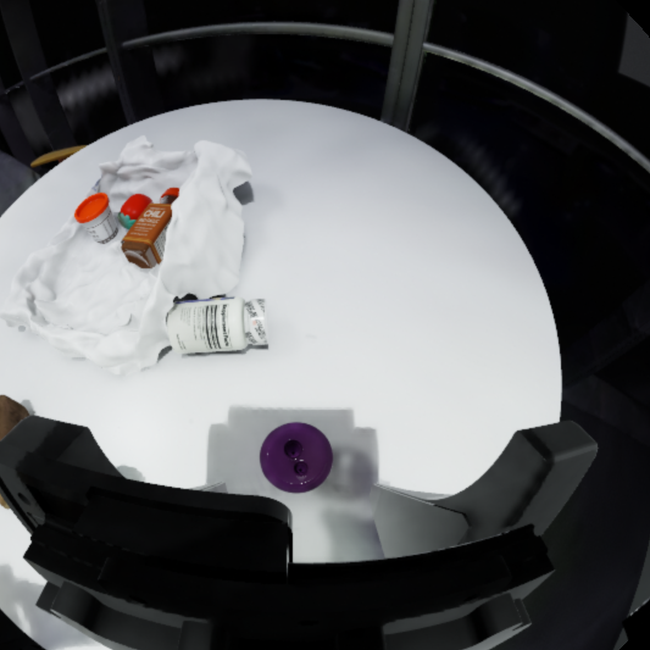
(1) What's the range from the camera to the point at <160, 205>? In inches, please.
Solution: Its depth is about 12.1 in.
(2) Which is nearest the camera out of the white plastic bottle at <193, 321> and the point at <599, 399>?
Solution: I'd say the white plastic bottle at <193, 321>.
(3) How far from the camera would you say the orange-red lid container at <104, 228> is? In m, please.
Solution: Somewhere near 0.310 m.
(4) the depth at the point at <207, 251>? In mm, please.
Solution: 275 mm or so.
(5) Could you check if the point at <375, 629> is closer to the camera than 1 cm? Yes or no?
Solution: no
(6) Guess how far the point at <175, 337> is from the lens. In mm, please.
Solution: It's 235 mm away.
